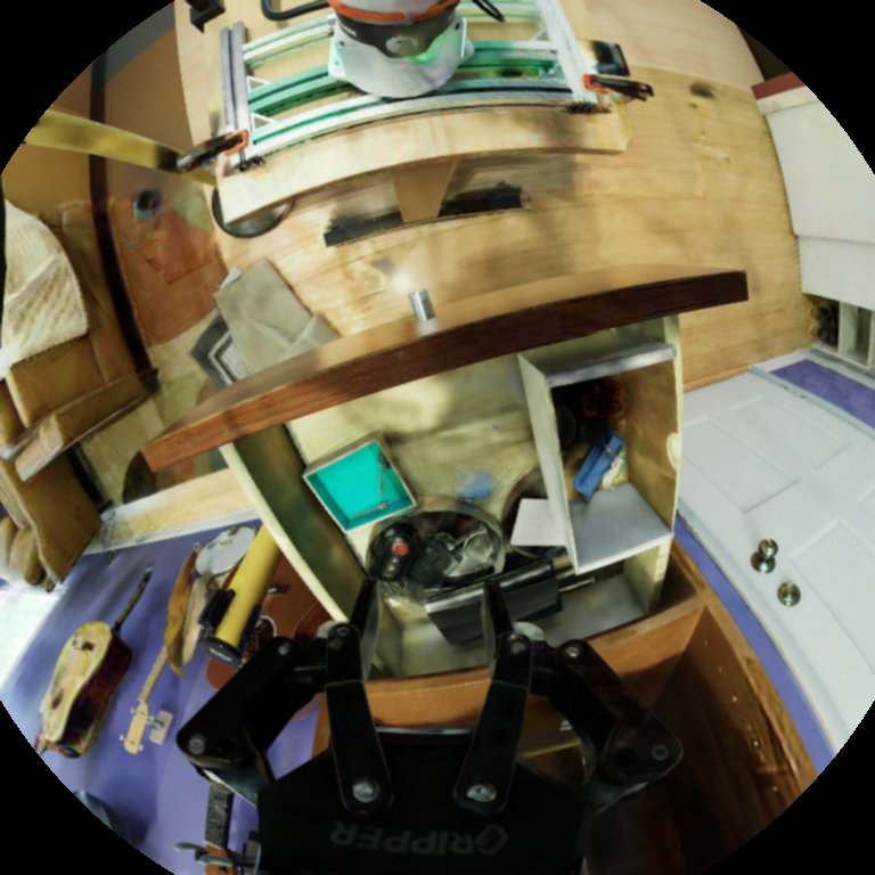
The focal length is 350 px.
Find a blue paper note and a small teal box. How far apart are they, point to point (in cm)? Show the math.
Blue paper note: at (473, 487), depth ≈ 29.7 cm
Small teal box: at (349, 479), depth ≈ 29.0 cm
Difference across the image ≈ 10.6 cm
Depth difference = 29.7 − 29.0 = 0.7 cm
Total distance = √(difference across the image² + depth difference²) = √(10.6² + 0.7²) = 10.6 cm
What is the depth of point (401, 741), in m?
0.066
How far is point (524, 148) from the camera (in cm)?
36.2
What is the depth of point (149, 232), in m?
0.922
